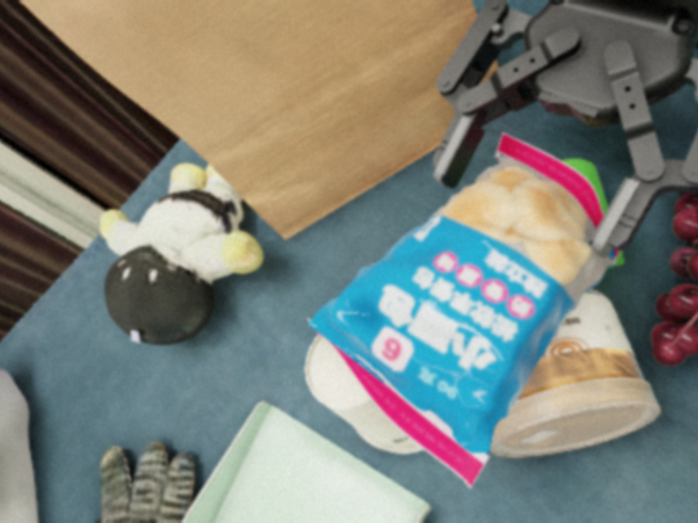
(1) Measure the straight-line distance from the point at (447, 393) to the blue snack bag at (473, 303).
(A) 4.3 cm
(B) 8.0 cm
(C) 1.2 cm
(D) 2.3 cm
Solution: A
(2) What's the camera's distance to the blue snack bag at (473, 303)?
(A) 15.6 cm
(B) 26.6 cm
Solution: B
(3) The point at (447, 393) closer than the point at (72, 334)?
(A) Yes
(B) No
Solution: A
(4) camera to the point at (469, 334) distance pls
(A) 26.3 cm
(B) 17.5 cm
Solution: A
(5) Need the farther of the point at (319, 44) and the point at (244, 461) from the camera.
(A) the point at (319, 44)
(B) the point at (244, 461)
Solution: B
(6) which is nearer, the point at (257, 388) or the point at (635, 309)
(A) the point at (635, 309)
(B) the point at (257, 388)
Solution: A
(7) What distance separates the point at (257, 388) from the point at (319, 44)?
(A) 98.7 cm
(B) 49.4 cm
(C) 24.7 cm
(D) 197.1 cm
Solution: C
